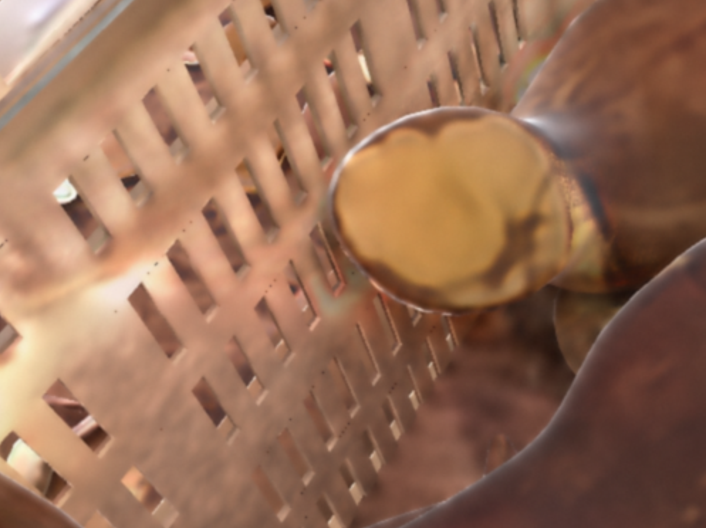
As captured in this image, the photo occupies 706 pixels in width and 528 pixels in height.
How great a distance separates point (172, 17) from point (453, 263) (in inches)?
3.68

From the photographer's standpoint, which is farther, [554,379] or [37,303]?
[554,379]

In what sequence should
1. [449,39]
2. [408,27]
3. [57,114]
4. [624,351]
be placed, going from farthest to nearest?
[449,39]
[408,27]
[624,351]
[57,114]

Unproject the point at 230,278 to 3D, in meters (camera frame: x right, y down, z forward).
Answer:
(-0.030, 0.004, 0.223)

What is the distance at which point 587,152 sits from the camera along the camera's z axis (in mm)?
251

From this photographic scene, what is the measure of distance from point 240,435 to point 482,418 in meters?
0.105

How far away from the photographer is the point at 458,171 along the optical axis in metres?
0.233

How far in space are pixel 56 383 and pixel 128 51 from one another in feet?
0.758

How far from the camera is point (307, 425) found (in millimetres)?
270

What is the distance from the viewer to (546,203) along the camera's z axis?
22.6 centimetres

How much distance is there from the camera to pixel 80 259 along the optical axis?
17.7cm

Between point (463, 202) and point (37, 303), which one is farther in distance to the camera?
point (463, 202)

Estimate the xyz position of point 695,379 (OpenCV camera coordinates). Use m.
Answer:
(0.066, 0.022, 0.180)

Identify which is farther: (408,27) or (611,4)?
(611,4)

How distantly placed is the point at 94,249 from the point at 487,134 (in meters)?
0.104

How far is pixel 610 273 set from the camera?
0.269 m

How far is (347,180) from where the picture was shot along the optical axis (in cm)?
24.2

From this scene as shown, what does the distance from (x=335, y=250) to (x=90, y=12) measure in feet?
0.384

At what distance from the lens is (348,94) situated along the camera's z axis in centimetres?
24.7

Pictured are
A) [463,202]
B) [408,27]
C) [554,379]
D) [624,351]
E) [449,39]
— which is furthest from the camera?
[554,379]

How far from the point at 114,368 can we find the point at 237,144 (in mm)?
58

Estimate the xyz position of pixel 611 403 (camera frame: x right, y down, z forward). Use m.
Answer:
(0.052, 0.028, 0.188)

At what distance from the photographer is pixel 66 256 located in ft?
0.569
